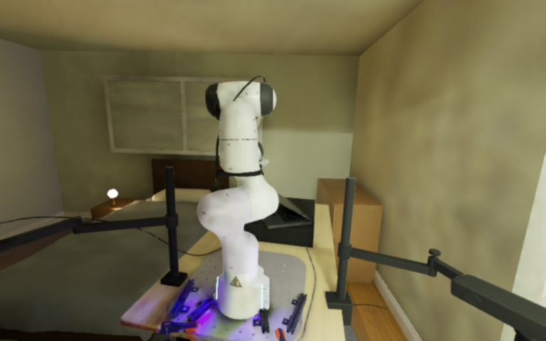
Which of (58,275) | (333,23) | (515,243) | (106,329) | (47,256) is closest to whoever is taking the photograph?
(515,243)

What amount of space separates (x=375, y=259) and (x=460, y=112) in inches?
44.63

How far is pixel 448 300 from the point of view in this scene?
139.5cm

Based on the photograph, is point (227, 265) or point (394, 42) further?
point (394, 42)

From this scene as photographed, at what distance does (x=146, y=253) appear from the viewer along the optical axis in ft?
6.099

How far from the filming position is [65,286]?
1467mm

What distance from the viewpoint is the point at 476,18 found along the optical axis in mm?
1259

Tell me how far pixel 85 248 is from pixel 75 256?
0.131 meters

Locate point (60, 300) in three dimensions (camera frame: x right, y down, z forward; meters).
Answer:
(-1.217, 0.745, 1.386)

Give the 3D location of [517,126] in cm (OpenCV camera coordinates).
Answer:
(103.1, -18.4, 102.1)

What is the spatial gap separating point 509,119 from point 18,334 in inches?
112.52

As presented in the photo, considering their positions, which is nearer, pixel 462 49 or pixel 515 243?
pixel 515 243

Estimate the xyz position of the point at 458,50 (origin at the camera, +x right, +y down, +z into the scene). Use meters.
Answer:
(1.058, -0.686, 1.380)

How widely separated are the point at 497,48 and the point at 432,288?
4.548 feet

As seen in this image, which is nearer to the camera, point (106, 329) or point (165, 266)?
point (106, 329)

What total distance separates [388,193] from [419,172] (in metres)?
0.515

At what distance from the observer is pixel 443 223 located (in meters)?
1.464

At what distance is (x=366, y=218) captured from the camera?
2.289 meters

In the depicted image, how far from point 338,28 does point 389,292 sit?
2438mm

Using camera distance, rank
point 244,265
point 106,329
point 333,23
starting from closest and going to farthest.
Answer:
point 244,265
point 106,329
point 333,23

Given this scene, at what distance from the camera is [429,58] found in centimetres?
166.1

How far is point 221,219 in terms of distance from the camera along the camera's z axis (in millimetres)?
630

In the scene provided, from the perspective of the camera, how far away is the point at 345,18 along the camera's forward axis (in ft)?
6.751
